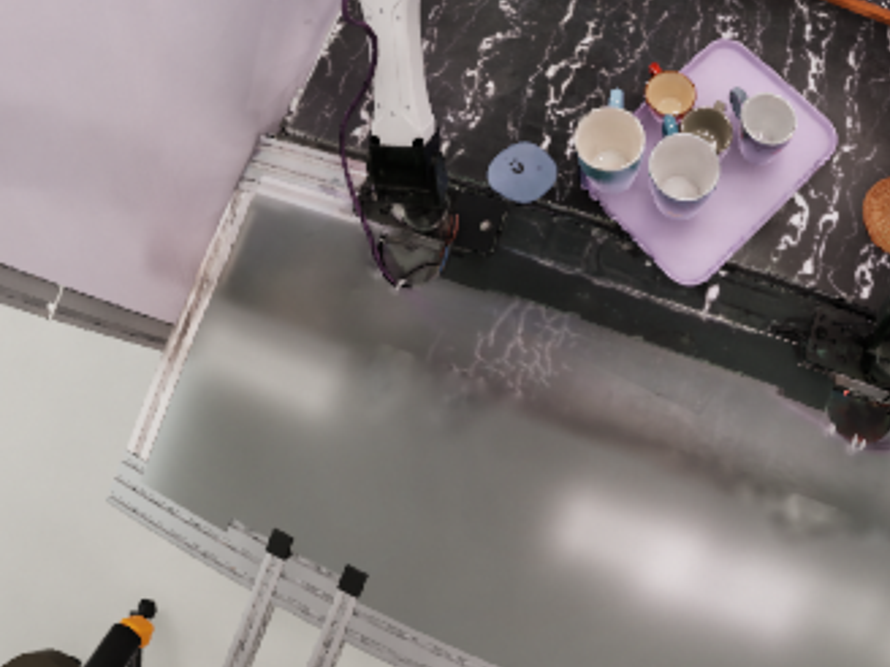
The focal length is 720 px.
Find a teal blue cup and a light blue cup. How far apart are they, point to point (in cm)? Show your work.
Teal blue cup: pixel (693, 164), depth ≈ 81.3 cm
Light blue cup: pixel (611, 136), depth ≈ 85.6 cm
Difference across the image ≈ 9.8 cm
Depth difference = 85.6 - 81.3 = 4.3 cm
Total distance = √(difference across the image² + depth difference²) = √(9.8² + 4.3²) = 10.7 cm
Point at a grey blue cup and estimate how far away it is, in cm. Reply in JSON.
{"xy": [774, 112], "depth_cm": 78.3}
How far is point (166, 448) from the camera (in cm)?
98.9
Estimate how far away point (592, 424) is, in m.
0.824
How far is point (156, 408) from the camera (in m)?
1.033
